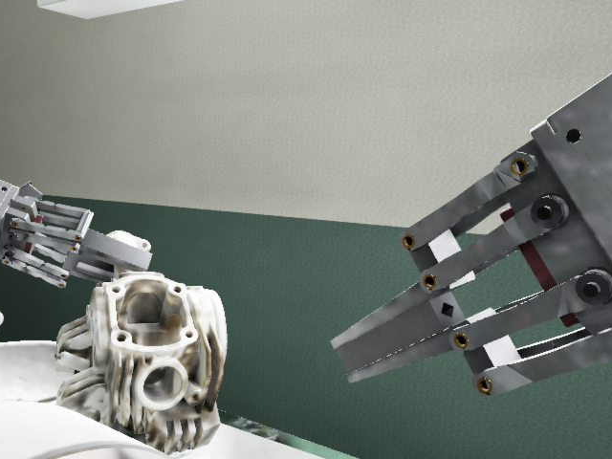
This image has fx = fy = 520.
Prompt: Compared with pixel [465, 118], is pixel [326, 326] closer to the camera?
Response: No.

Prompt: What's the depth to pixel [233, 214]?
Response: 4.9 ft.

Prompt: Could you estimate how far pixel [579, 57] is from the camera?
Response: 3.2 ft.

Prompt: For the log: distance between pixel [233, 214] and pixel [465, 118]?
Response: 2.3 ft.

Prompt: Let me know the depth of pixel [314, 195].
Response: 4.4 ft.

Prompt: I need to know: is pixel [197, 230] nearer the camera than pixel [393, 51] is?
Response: No.

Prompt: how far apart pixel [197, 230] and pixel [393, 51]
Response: 2.5 ft.

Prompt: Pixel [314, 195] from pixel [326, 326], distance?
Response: 1.1 ft.

